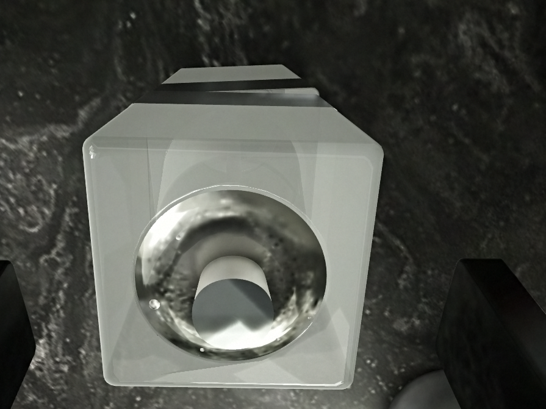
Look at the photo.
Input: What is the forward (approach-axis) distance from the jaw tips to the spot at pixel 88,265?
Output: For the fingertips to be even with the spot at pixel 88,265, the arm must advance 4.9 in.
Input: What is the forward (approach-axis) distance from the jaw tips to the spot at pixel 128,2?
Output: For the fingertips to be even with the spot at pixel 128,2, the arm must advance 5.6 in.
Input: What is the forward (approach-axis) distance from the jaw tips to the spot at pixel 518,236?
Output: For the fingertips to be even with the spot at pixel 518,236, the arm must advance 5.0 in.
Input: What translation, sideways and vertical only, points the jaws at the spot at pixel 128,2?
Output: Centering the claw on the spot at pixel 128,2 means moving it 1.7 in left and 1.3 in up.
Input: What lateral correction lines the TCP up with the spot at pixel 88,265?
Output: To line the gripper up with the spot at pixel 88,265, it needs to move 2.8 in left.
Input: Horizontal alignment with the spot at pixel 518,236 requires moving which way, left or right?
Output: Relative to the end effector, the spot at pixel 518,236 falls on the right.
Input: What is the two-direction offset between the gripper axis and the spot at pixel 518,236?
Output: To center the spot at pixel 518,236 on the tool axis, the gripper moves 5.4 in right and 2.7 in down.
